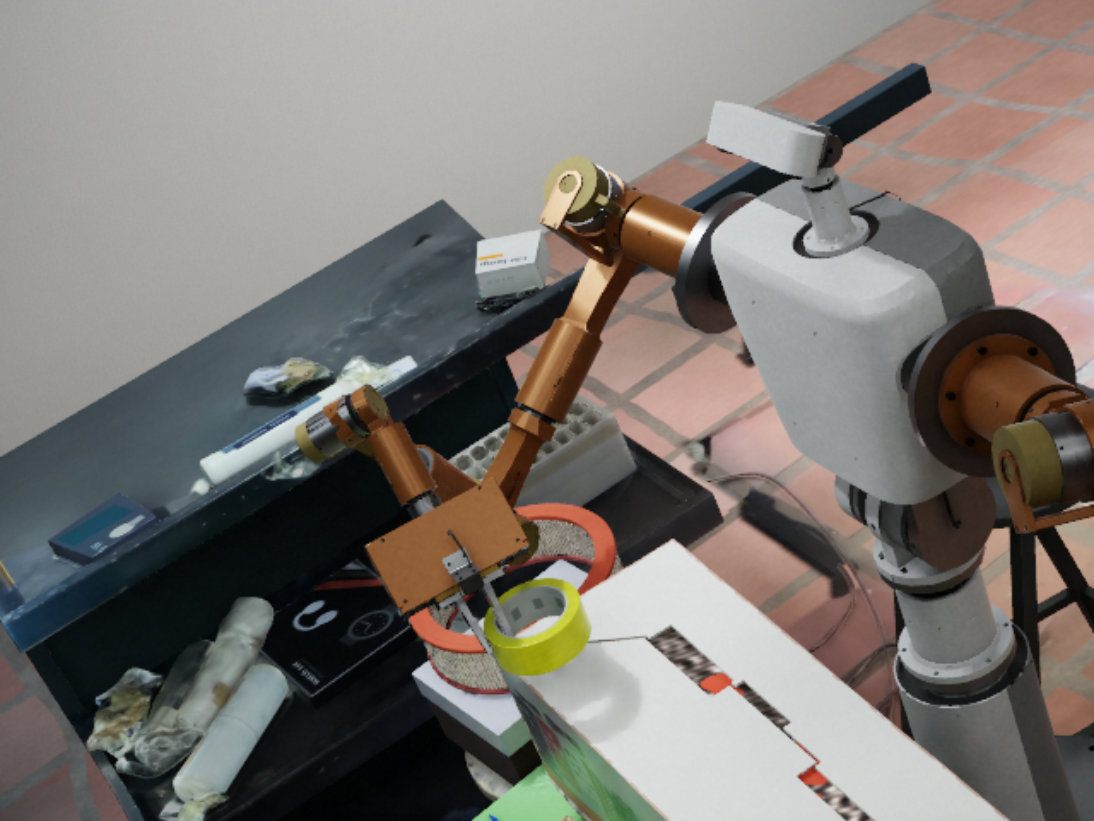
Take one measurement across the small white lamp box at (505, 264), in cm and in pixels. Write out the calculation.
Real size ≈ 10.9 cm
Edge pixels: (475, 270), (550, 257)
Size in pixels = sqrt((550 - 475)^2 + (270 - 257)^2) = 76 px
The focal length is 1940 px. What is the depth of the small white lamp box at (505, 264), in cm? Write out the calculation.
Depth = focal length * real size / size in pixels = 1940 * 10.9 / 76 = 278.2 cm
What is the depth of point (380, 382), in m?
2.568
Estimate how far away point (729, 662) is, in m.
2.089
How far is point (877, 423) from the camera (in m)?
1.958
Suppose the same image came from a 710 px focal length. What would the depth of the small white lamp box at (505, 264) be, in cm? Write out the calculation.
Depth = focal length * real size / size in pixels = 710 * 10.9 / 76 = 101.8 cm
